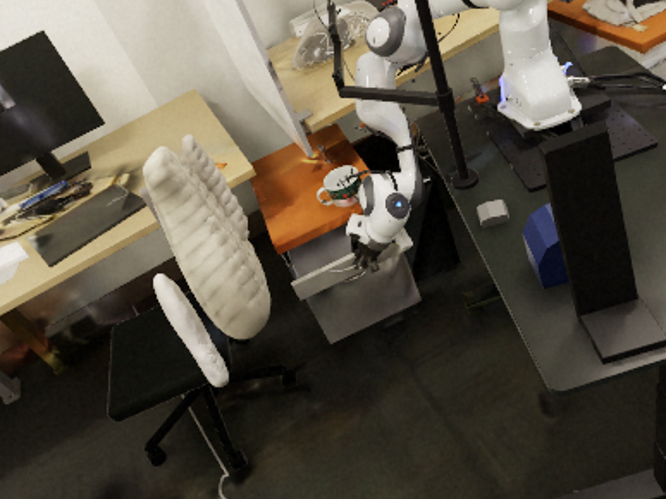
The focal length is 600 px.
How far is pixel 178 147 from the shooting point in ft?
7.113

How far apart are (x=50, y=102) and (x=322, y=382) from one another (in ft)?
4.498

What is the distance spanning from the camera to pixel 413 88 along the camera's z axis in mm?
2938

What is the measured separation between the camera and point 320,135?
2348 millimetres

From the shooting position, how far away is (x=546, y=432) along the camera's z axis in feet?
5.908

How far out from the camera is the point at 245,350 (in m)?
2.477

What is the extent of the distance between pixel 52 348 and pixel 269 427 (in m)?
1.190

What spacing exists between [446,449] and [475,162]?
35.75 inches

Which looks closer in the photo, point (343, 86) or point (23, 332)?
point (343, 86)

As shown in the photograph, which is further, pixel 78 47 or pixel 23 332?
pixel 23 332

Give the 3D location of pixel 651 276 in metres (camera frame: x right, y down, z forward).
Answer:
(0.590, 0.049, 1.111)

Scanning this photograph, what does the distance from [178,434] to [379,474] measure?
82.8 centimetres

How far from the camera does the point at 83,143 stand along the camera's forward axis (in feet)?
8.120

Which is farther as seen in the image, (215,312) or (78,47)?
(78,47)

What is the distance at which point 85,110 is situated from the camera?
7.038ft

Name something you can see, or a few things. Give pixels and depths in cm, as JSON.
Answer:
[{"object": "black l-shaped panel", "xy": [589, 276], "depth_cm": 101.1}]

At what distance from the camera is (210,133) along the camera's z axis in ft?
7.083

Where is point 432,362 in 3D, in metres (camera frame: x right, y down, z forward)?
(0.352, 0.398, 2.122)
